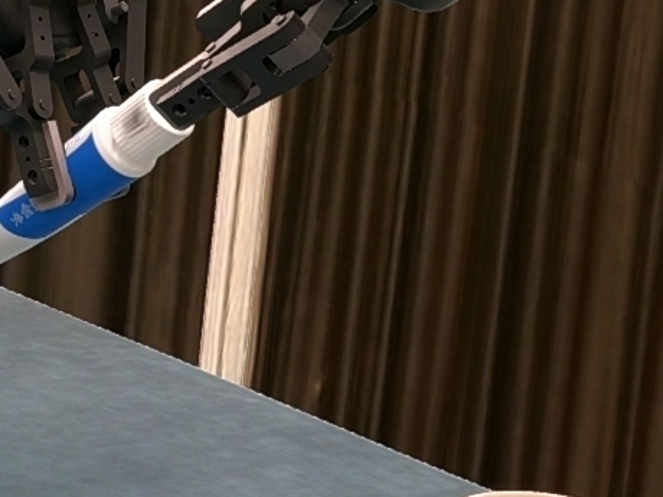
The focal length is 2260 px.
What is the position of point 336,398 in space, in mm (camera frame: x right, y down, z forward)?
(4, 125, 1889)

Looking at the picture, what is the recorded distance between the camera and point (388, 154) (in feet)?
6.00

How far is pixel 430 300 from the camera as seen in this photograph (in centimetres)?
181.8

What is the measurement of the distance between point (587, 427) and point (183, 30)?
0.48 m

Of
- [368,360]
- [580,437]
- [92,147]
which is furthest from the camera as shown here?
[368,360]

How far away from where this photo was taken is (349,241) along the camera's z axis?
1862mm

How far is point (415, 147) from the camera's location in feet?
5.94

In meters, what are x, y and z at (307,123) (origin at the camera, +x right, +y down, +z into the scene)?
(-0.020, -0.104, 1.879)

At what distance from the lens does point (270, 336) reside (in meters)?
1.93

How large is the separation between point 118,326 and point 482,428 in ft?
1.17

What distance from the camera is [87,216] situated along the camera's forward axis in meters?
1.96

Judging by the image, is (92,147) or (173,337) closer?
(92,147)

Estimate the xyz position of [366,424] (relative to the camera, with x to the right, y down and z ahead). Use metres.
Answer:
(0.029, 0.145, 1.872)

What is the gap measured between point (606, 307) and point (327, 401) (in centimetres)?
28.8

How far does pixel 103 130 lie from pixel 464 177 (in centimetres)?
80.3

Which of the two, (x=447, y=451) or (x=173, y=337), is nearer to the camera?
(x=447, y=451)

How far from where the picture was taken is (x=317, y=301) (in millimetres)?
1892

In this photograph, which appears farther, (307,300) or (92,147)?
(307,300)

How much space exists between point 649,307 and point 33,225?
0.75 m

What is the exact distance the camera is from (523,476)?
1778 mm

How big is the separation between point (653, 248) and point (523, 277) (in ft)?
0.39

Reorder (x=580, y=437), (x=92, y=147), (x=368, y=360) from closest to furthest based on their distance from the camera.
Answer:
(x=92, y=147) < (x=580, y=437) < (x=368, y=360)

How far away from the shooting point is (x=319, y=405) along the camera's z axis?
190.3cm
